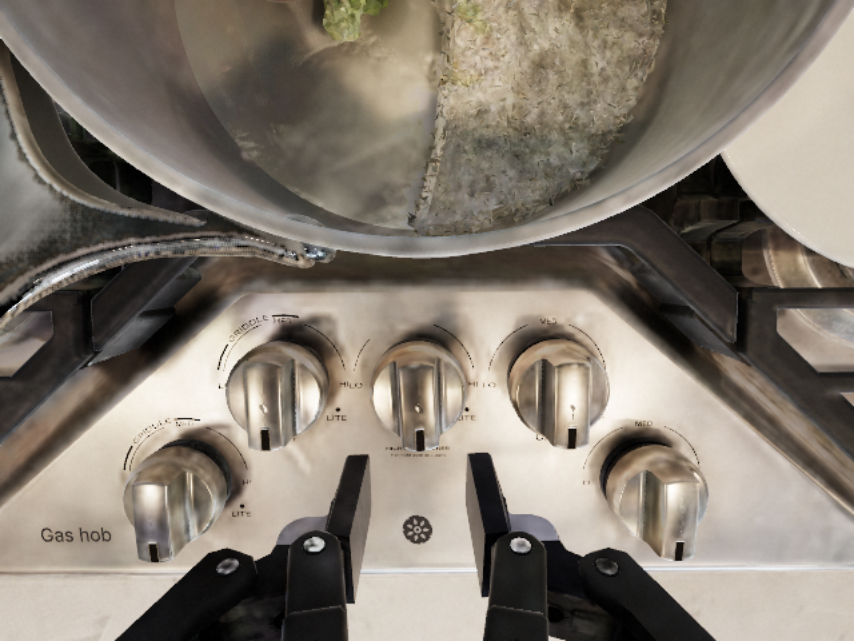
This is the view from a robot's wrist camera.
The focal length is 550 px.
Work out how much the end effector should move sideways and vertically to point at pixel (412, 219). Measure in cm. A rough figure will do. Reply in plain English.
=> Correction is 0 cm left and 7 cm up.
Pixel (348, 351): left or right of the hand? Reply in plain English.
=> Looks like left.
I need to line up with pixel (723, 46). How far sideways? Measure in cm. A rough figure will do. Reply in plain English.
=> About 9 cm right.
Measure how far pixel (723, 46) sits above or below the gripper's centerline in the wrist view. Measure in cm. A rough figure will do. Reply in plain English.
=> Nudge it 13 cm up.
